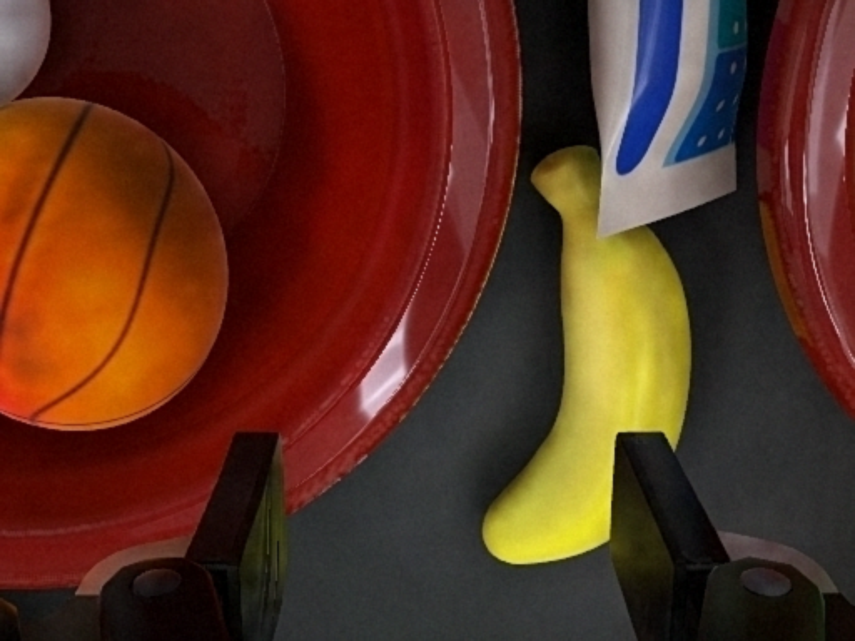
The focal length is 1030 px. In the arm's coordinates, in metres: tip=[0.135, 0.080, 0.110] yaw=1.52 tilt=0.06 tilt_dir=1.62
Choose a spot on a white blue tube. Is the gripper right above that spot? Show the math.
White blue tube: pixel (662, 67)
Going straight down, the gripper lands at: (420, 315)
Gap right in the image: about 0.043 m
Gap up in the image: about 0.058 m
Image right, in the arm's axes = (cos(yaw), sin(yaw)) = (cos(1.52), sin(1.52)) = (0.051, 0.999)
Image up, in the arm's axes = (-sin(yaw), cos(yaw)) = (-0.999, 0.051)
Move = gap right * image right + gap up * image up = 0.043 * (0.051, 0.999) + 0.058 * (-0.999, 0.051) = (-0.056, 0.046) m
New position = tip + move = (0.135, 0.080) + (-0.056, 0.046) = (0.079, 0.126) m
Length of the move = sqrt((-0.056)^2 + 0.046^2) = 0.072 m
Lined up (within 0.02 m)? 0.072 >= 0.02, so no
